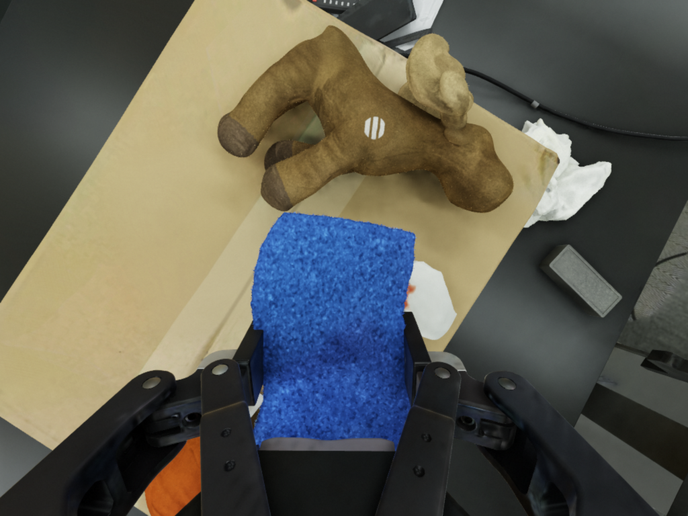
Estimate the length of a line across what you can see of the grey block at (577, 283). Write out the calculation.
True size ≈ 5.9 cm
Edge pixels: (567, 294), (593, 268)
Size in the image = sqrt((593 - 567)^2 + (294 - 268)^2) = 37 px
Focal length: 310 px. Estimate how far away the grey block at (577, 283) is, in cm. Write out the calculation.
Distance = focal length * true size / size in the image = 310 * 5.9 / 37 = 49.4 cm
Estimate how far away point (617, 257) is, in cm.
53.4
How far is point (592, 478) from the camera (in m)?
0.07
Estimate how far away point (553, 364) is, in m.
0.53
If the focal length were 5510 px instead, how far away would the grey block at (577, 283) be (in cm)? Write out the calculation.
Distance = focal length * true size / size in the image = 5510 * 5.9 / 37 = 878.6 cm
